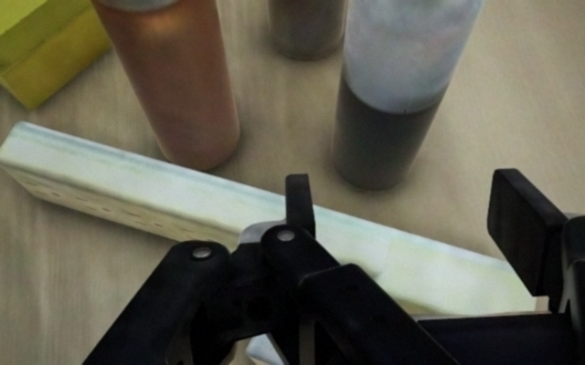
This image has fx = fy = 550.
(1) Tell me: the spot at pixel [516, 212] or the bottle at pixel [398, 108], which is nearer the camera?
Solution: The spot at pixel [516, 212].
(2) Tell me: the spot at pixel [365, 277] or the spot at pixel [174, 197], which is nearer the camera?
Solution: The spot at pixel [365, 277].
(3) Tell me: the spot at pixel [123, 117] or the spot at pixel [49, 156], which is nearer the camera?
Solution: The spot at pixel [49, 156].
(4) Tell me: the spot at pixel [442, 29] or the spot at pixel [255, 106], which is nearer the camera?
Solution: The spot at pixel [442, 29].
(5) Could you tell me how far apart the bottle at pixel [398, 108] and the spot at pixel [516, 212] really are, in inches?
Solution: 3.6 inches.
(6) How much distance lies between the spot at pixel [365, 277] and the spot at pixel [174, 197], point to point, in inches?
Solution: 6.8 inches.
(7) Using depth, how far is the spot at pixel [255, 106] from the spot at pixel [442, 29], in inches?
Solution: 6.6 inches.
